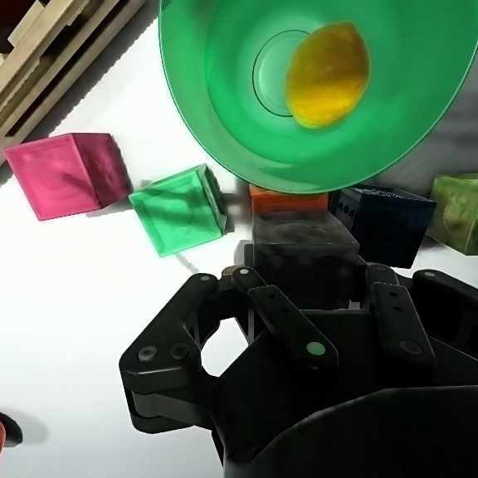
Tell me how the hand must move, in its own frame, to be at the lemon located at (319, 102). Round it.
Right 1 in, up 4 in and forward 1 in
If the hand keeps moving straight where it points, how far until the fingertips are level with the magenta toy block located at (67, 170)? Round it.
1 in
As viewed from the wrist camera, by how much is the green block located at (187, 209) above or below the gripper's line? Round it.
Up 1 in
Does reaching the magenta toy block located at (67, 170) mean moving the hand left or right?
Left
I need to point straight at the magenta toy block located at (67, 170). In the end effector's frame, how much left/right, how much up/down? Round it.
Left 6 in and up 2 in
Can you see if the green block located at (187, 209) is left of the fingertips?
Yes
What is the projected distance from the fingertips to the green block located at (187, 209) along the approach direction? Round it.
1 in
